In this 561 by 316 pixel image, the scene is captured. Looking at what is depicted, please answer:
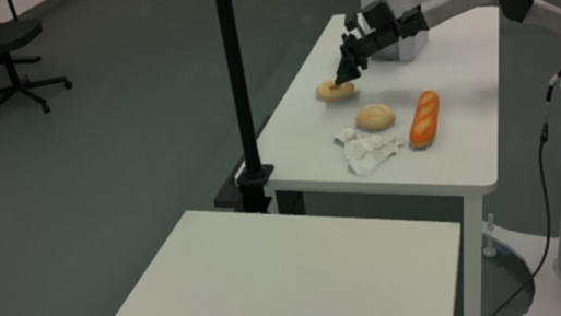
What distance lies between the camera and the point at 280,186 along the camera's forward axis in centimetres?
158.3

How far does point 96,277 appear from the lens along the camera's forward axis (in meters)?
2.60

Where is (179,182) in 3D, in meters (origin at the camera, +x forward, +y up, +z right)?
(3.161, -0.114, -0.478)

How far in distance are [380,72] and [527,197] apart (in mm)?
1009

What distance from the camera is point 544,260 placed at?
2.08 metres

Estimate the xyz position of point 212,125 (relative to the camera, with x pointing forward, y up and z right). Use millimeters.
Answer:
(3658, 180, -371)

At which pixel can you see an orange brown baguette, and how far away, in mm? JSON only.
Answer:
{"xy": [427, 125], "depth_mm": 1631}

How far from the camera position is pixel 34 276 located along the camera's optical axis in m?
2.66

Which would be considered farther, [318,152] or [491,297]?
[491,297]

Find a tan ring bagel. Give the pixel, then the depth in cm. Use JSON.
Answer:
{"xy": [331, 93], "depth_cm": 190.4}

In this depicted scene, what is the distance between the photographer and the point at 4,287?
2619 mm

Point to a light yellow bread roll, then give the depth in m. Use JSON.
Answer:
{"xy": [376, 115], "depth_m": 1.717}

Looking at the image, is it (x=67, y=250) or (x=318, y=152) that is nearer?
(x=318, y=152)

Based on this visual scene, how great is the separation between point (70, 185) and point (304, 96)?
5.736ft

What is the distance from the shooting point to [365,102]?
1.88 meters

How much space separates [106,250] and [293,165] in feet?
4.58

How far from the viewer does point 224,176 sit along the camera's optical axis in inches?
123.76

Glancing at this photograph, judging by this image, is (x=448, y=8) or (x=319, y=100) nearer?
(x=448, y=8)

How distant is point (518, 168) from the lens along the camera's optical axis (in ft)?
9.38

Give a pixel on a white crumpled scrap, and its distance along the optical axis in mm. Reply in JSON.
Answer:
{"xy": [365, 151], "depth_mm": 1605}

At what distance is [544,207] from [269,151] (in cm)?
138.9
